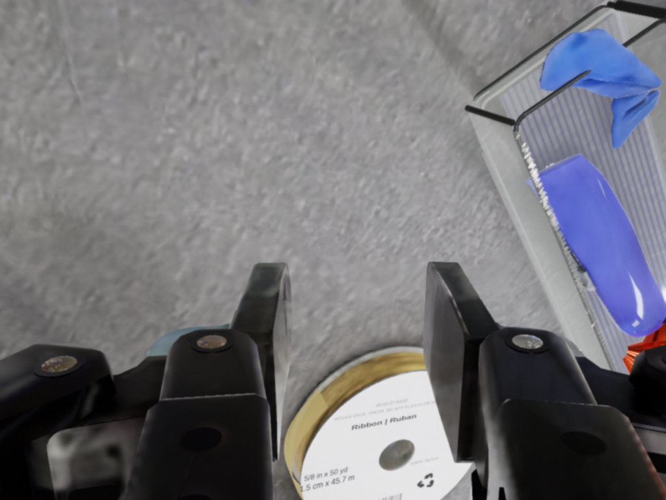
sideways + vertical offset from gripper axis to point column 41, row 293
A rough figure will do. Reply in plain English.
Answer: Aligning the claw with point column 41, row 293 in the gripper's frame takes 0.11m to the left and 0.03m down.
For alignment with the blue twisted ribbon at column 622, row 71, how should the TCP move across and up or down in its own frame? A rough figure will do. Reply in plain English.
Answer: Aiming the tool tip at the blue twisted ribbon at column 622, row 71 without moving forward requires 0.10m to the right and 0.05m up.
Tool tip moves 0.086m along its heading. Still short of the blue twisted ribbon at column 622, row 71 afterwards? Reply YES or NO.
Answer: YES
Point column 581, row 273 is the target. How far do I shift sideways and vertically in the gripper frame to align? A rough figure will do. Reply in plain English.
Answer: In the tool frame, pointing the fingers straight at point column 581, row 273 calls for a shift of 0.12m to the right and 0.05m down.
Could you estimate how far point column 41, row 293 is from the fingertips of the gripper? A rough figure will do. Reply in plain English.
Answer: Distance from the claw tips to point column 41, row 293 is estimated at 0.16m.
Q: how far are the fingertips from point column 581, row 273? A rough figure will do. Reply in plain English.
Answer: The gap between the jaw tips and point column 581, row 273 is about 0.21m.
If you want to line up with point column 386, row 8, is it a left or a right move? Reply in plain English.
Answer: Aligning the TCP with point column 386, row 8 requires a shift to the right.
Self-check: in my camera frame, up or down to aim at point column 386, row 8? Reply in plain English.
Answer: Pointing the TCP at point column 386, row 8 means moving it in the image up.
